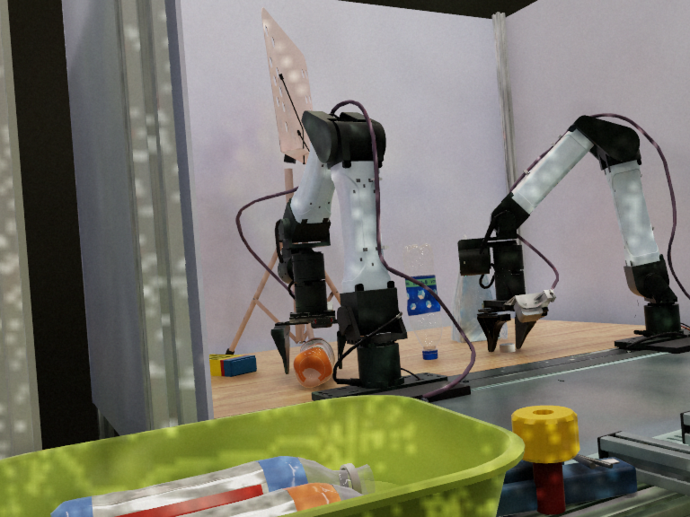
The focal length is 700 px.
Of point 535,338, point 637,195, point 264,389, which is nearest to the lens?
point 264,389

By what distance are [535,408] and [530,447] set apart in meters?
0.040

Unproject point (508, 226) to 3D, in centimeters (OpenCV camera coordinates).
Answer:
(30.6, -6.0, 130.0)

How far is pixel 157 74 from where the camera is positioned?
2.159 feet

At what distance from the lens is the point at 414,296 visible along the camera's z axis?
1.356m

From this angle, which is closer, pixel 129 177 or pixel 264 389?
pixel 129 177

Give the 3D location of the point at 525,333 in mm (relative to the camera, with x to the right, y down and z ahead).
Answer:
(354, 148, 1360)

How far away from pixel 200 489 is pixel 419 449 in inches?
6.97

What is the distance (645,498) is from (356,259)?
580 mm

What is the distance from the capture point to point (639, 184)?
4.202 feet

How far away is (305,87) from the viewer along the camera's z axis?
170.1cm

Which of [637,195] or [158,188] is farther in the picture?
[637,195]

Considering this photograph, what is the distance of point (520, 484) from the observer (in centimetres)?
52.0

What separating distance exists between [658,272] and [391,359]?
0.589 metres

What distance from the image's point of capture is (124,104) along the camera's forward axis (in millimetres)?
670

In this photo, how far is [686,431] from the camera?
2.139 feet

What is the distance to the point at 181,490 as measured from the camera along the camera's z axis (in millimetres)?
459
